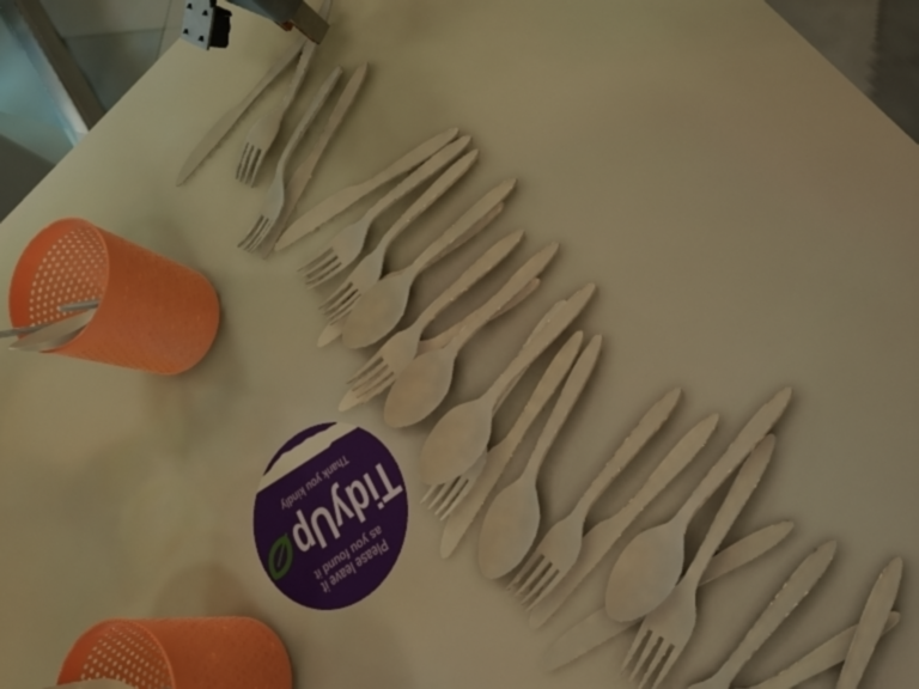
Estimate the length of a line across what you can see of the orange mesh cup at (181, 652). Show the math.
Actual span: about 12.6 cm
Edge pixels: (68, 652), (285, 652)
Span in pixels = 285 - 68 = 217 px
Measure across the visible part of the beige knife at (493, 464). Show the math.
Actual span: about 15.5 cm
Edge pixels: (440, 549), (580, 330)
Span in pixels = sqrt((580 - 440)^2 + (549 - 330)^2) = 260 px
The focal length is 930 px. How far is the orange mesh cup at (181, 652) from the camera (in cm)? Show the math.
Distance from the camera = focal length * actual span / span in pixels = 930 * 12.6 / 217 = 54.0 cm
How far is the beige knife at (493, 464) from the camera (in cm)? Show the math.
Distance from the camera = focal length * actual span / span in pixels = 930 * 15.5 / 260 = 55.4 cm
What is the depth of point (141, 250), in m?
0.62
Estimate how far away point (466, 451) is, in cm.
54.8
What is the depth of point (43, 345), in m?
0.57
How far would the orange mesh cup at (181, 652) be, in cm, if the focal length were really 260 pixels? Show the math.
Distance from the camera = focal length * actual span / span in pixels = 260 * 12.6 / 217 = 15.1 cm
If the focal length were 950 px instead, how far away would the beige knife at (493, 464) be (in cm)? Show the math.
Distance from the camera = focal length * actual span / span in pixels = 950 * 15.5 / 260 = 56.6 cm
